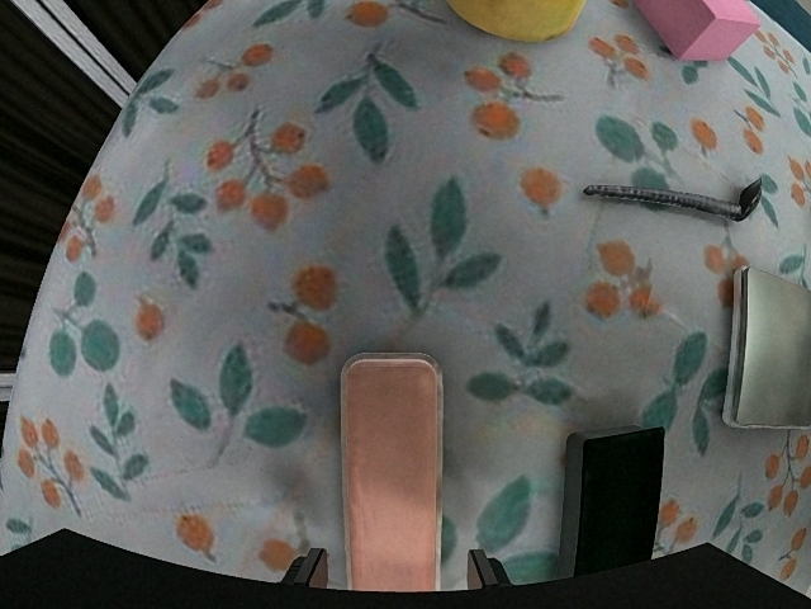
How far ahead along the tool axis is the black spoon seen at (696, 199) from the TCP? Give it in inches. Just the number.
0.4
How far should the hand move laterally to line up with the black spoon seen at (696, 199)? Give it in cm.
18.5 to the right
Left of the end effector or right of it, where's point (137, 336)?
left
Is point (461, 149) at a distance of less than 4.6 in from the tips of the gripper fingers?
nope
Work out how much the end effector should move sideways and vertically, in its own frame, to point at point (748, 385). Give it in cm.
21.7 to the right and 7.8 up
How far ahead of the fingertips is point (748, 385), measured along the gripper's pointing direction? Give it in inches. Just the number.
0.3
